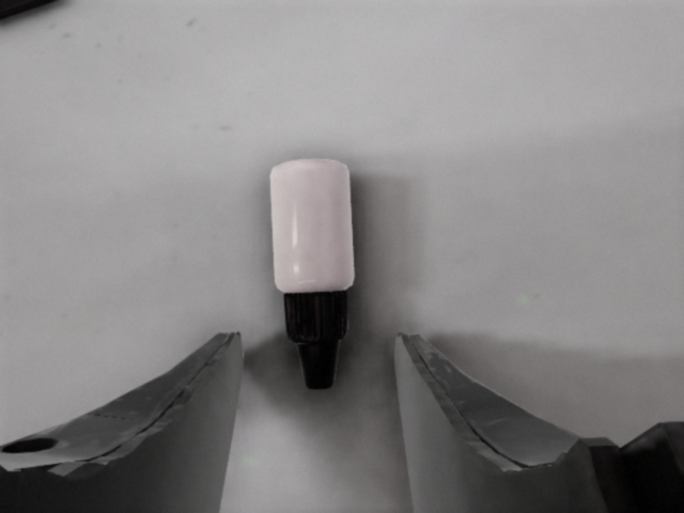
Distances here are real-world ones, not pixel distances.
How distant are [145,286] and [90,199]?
0.028 meters

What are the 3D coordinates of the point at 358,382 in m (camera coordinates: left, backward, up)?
(-0.004, -0.152, -0.034)

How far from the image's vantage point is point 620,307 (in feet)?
0.501

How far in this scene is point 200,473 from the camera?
105mm

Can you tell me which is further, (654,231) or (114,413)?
(654,231)

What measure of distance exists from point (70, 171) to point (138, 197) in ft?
0.066

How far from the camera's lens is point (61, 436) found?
2.89 inches

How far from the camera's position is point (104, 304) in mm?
153

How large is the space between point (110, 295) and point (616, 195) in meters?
0.140

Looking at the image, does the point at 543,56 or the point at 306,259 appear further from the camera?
the point at 543,56

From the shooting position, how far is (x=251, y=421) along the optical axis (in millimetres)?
152

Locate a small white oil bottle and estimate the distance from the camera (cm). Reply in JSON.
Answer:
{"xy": [325, 241], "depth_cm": 13.4}

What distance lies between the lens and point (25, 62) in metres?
0.156

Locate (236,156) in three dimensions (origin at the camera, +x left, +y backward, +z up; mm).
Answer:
(29, -155, 27)

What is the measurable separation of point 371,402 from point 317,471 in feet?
0.076

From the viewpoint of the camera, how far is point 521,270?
153mm

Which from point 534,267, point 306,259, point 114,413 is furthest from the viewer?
point 534,267

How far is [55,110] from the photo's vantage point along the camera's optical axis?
0.510 feet
